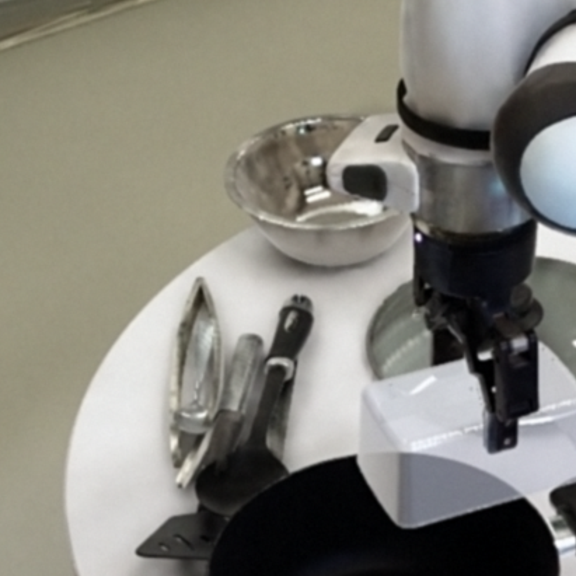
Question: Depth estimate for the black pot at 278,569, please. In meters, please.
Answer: 1.4 metres

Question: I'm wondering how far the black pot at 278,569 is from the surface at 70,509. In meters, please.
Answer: 0.2 metres

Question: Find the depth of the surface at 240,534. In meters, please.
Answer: 1.4 metres

